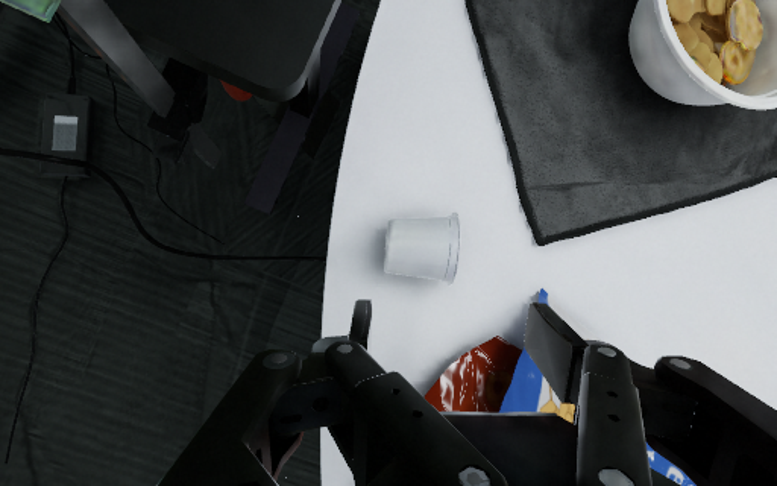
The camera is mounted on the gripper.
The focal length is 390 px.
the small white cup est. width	4.7 centimeters.
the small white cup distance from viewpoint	24.9 centimeters.
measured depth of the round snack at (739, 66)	32.1 centimeters.
